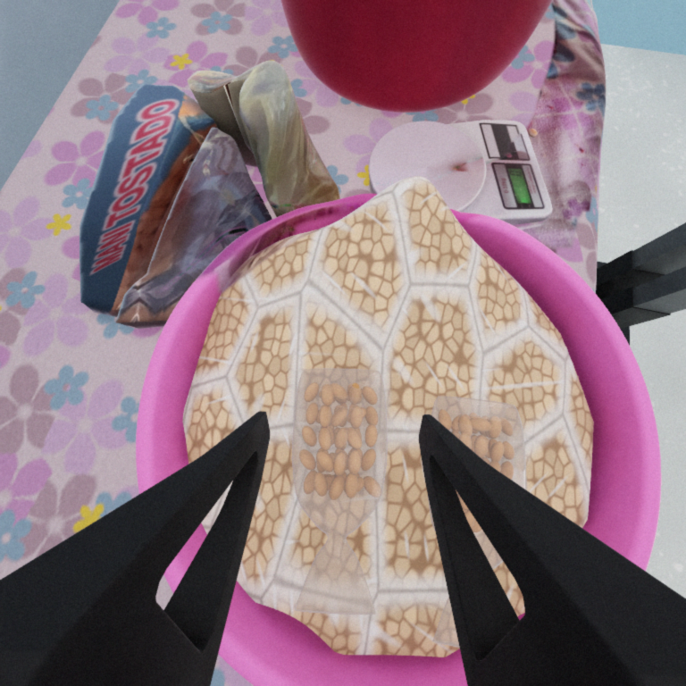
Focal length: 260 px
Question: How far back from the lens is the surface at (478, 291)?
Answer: About 7.5 in

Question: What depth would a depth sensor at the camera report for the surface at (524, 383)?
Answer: About 7.4 in

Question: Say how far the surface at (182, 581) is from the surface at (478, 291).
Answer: About 8.4 in

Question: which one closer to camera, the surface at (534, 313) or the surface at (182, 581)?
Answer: The surface at (182, 581)

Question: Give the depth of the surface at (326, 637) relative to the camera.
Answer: About 6.6 in

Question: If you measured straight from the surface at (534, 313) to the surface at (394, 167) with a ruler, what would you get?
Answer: About 9.6 in

